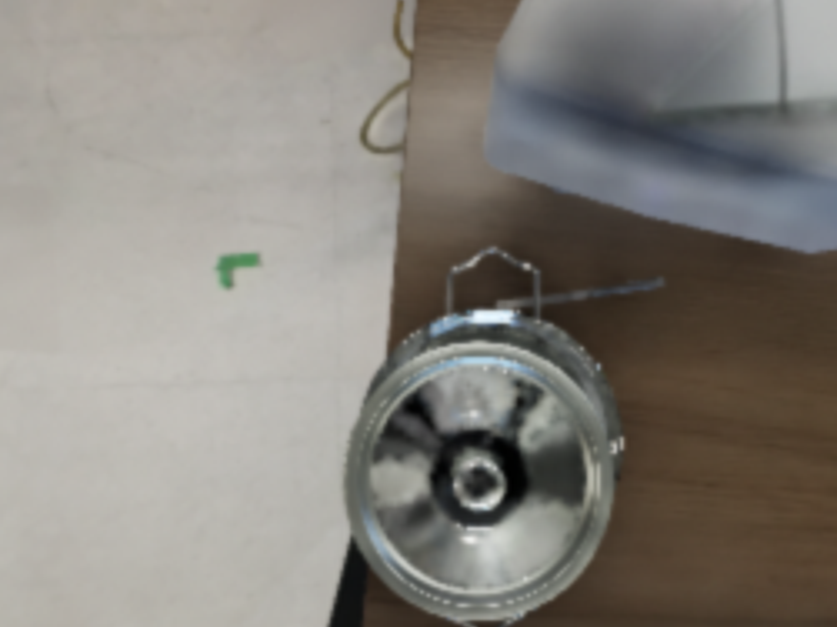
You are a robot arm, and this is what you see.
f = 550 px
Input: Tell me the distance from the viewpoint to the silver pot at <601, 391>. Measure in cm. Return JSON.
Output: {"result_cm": 20.7}
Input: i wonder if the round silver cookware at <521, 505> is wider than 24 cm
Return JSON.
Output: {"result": false}
